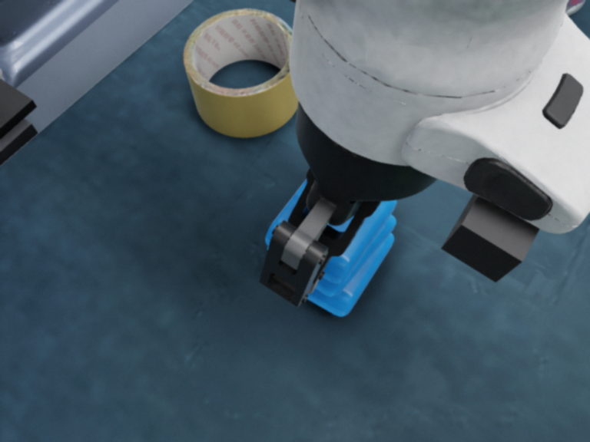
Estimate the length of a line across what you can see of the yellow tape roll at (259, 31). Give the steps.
True span ≈ 10.4 cm
Opposite edges: (234, 9), (246, 138)
Span in pixels = sqrt((246 - 234)^2 + (138 - 9)^2) = 130 px
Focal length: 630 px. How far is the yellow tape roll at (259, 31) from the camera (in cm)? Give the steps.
Distance = focal length * true span / span in pixels = 630 * 10.4 / 130 = 50.4 cm
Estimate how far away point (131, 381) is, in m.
0.420
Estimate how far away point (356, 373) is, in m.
0.415
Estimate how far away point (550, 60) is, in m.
0.218
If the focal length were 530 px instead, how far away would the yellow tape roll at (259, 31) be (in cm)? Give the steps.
Distance = focal length * true span / span in pixels = 530 * 10.4 / 130 = 42.4 cm
